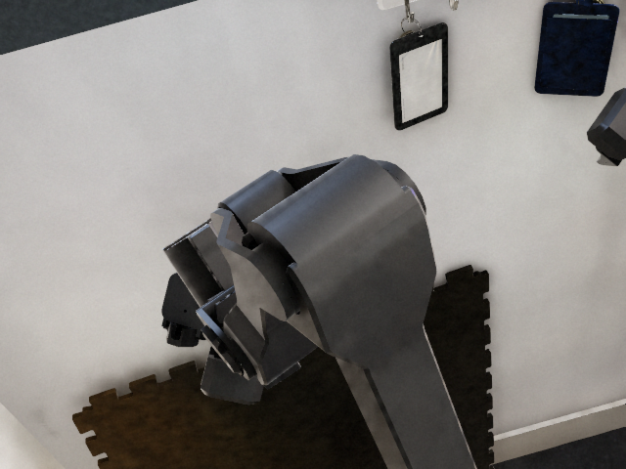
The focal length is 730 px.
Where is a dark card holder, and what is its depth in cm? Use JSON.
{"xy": [567, 69], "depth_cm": 78.3}
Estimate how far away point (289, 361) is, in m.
0.56
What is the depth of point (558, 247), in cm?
102.7
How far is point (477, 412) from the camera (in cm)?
124.2
